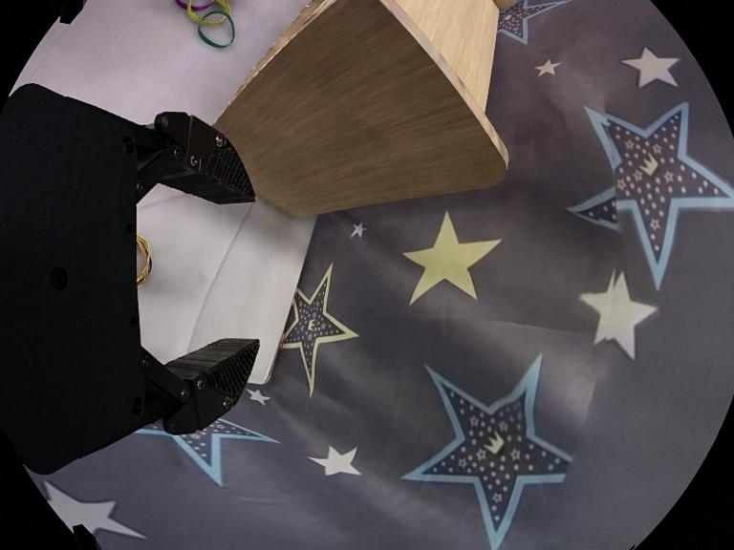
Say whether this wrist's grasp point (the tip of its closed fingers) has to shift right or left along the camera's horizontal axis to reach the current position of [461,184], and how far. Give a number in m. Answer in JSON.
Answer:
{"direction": "right", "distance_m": 0.164}

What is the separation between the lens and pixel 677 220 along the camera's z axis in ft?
0.530

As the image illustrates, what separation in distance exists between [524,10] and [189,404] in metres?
0.609

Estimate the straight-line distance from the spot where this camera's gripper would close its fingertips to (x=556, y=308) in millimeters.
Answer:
241

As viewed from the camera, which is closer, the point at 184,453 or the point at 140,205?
the point at 184,453

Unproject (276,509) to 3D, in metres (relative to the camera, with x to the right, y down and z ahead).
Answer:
(-0.069, 0.179, 0.192)

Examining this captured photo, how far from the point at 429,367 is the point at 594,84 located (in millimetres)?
333

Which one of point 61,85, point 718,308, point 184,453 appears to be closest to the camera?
point 718,308

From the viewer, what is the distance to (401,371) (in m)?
0.333

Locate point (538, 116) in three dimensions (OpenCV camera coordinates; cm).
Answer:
(17.4, -16.2, 26.5)

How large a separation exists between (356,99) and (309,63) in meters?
0.046

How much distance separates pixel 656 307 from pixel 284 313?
495mm

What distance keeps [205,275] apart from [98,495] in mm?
344

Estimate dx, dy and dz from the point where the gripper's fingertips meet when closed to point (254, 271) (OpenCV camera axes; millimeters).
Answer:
(-97, -2, 285)

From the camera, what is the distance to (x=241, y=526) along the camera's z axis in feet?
0.507

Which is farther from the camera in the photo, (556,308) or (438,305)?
(438,305)

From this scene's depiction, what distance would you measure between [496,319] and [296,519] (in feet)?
0.759

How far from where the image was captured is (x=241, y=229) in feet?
1.500

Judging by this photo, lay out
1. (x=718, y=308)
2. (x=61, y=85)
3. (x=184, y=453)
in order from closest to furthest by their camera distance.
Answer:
(x=718, y=308) < (x=184, y=453) < (x=61, y=85)

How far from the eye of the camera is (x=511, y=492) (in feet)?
0.692

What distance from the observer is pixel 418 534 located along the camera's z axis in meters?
0.199

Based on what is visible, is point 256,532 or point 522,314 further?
point 522,314

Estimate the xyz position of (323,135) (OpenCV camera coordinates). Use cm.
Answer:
(-4.0, -12.8, 27.2)

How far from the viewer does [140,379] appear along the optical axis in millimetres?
68

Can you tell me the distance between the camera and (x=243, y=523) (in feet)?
0.520

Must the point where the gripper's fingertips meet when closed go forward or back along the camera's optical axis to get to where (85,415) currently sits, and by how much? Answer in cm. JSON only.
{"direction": "back", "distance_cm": 14.4}

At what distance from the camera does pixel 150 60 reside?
0.322 metres
